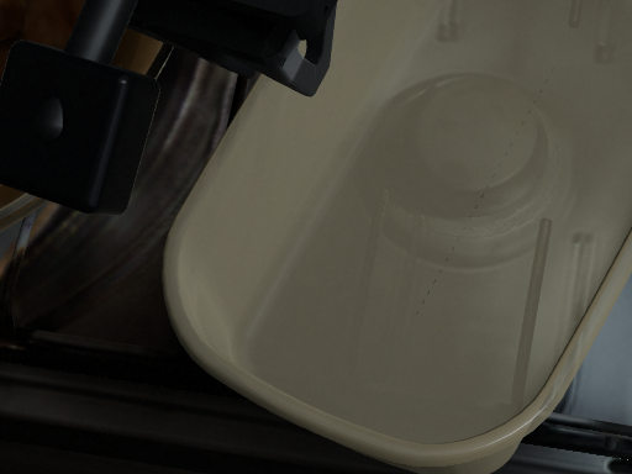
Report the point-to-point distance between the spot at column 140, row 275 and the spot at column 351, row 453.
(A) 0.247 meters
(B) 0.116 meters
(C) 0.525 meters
(B)
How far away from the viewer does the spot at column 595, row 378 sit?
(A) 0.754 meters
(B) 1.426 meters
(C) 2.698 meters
(A)
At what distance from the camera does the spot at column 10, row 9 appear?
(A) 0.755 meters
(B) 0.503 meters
(A)
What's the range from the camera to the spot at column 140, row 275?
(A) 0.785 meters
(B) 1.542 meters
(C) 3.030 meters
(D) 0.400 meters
(A)
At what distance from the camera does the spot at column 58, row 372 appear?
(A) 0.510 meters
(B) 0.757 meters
(B)
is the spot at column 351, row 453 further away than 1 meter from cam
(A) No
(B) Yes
(A)
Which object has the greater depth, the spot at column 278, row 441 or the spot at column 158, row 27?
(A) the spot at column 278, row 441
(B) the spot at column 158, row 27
(A)
